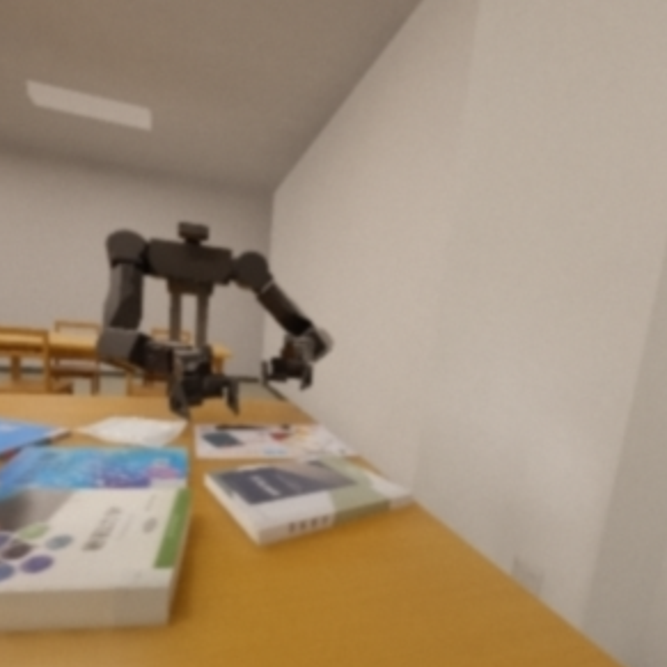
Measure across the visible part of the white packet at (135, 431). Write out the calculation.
True span ≈ 19.8 cm
Edge pixels: (82, 426), (178, 435)
Span in pixels = √((178 − 82)² + (435 − 426)²) = 96 px
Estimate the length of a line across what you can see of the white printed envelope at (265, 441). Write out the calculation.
True span ≈ 32.5 cm
Edge pixels: (194, 441), (340, 441)
Span in pixels = 340 − 194 = 146 px
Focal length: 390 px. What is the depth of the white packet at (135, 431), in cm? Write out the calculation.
Depth = focal length × true span / span in pixels = 390 × 19.8 / 96 = 80.4 cm
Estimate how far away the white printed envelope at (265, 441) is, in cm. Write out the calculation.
Depth = focal length × true span / span in pixels = 390 × 32.5 / 146 = 86.8 cm
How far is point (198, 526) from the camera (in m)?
0.48
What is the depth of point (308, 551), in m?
0.45
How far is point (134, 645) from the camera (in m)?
0.30
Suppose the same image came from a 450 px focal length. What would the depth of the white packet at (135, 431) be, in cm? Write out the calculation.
Depth = focal length × true span / span in pixels = 450 × 19.8 / 96 = 92.8 cm
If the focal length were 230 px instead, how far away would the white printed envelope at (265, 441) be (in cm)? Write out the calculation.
Depth = focal length × true span / span in pixels = 230 × 32.5 / 146 = 51.2 cm
